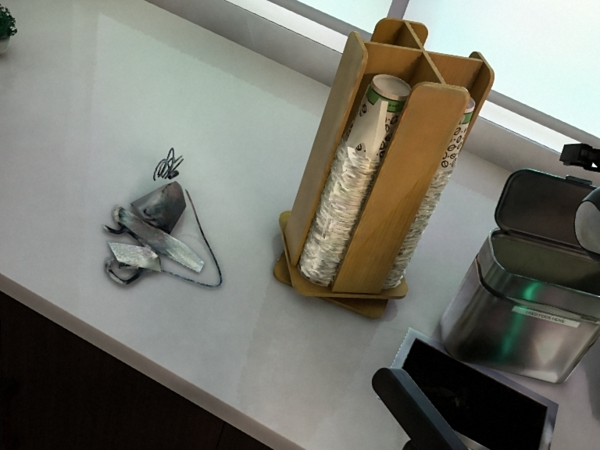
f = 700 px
Q1. Please determine how far apart the surface at (102, 57) and the wooden paper cup dispenser located at (419, 162) are. I need it in feet. Reply in plain English.
A1. Just about 3.2ft.

Q2. From the camera, how far is the surface at (391, 199)? I need it in feet. Reply in plain English.
A2. Around 3.7ft.

Q3. Is it the case that the wooden paper cup dispenser located at (419, 162) is closer to the camera than the gadget located at (151, 208)?
A3. yes

Q4. Distance of the paper cups located at (335, 219) from the lens? I need it in feet. Reply in plain English.
A4. It's roughly 3.8ft from the lens.

Q5. Am I right that the surface at (551, 245) is closer to the camera than the surface at (102, 57), or not?
A5. yes

Q6. Please tell me the depth of the surface at (217, 405) as seen from the camera. I need it in feet. Reply in plain English.
A6. It's about 3.5ft away.

